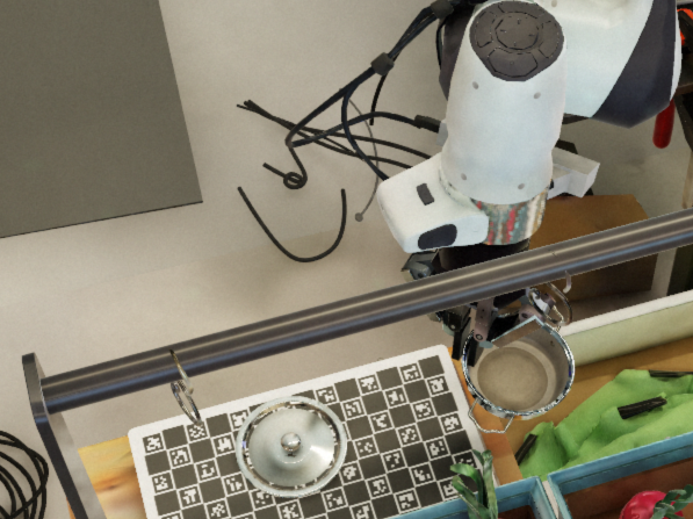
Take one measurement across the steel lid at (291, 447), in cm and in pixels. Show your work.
True size: about 7.6 cm
Endpoints: (248, 447), (334, 447)
Size in the image = 334 - 248 = 86 px
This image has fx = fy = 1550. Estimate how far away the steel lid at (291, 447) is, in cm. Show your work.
Depth = focal length * true size / size in the image = 1550 * 7.6 / 86 = 137.0 cm
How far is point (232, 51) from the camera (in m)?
2.491
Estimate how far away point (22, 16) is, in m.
2.536
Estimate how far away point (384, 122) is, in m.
2.402
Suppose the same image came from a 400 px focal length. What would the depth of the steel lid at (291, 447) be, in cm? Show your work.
Depth = focal length * true size / size in the image = 400 * 7.6 / 86 = 35.3 cm
